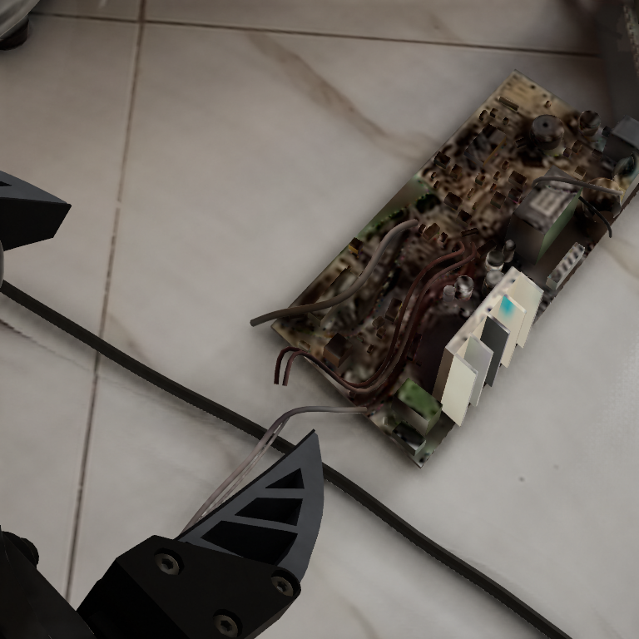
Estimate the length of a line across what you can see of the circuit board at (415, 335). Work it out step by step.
Physical size ≈ 8.0 cm
Opposite edges: (338, 254), (478, 401)
Size in the image = √((478 − 338)² + (401 − 254)²) = 203 px
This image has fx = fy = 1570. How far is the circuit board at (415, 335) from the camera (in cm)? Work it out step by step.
Distance from the camera = focal length × physical size / size in the image = 1570 × 8.0 / 203 = 61.9 cm
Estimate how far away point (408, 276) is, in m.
0.601
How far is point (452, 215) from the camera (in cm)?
61.7
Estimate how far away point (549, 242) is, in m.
0.610
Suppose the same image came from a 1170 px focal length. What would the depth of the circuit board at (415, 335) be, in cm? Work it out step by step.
Distance from the camera = focal length × physical size / size in the image = 1170 × 8.0 / 203 = 46.1 cm
